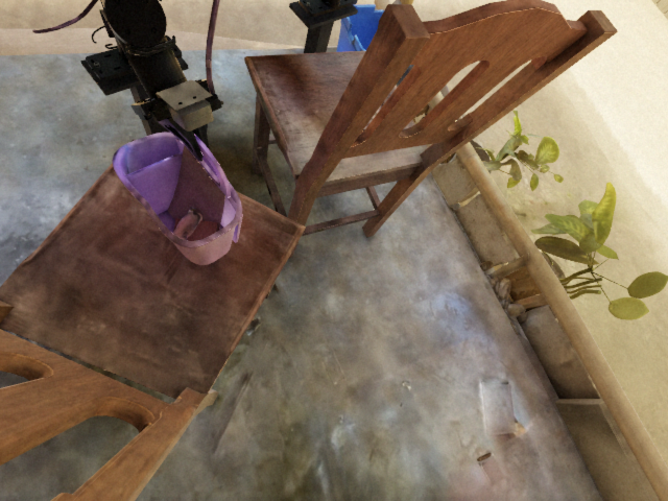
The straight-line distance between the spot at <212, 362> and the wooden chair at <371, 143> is 0.54 m.
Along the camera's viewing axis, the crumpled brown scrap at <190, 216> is 0.63 m out.
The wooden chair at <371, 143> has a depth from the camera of 0.73 m.
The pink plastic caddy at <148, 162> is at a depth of 0.61 m.
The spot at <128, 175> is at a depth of 0.55 m.
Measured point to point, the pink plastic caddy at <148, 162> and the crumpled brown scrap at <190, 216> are 0.12 m apart.
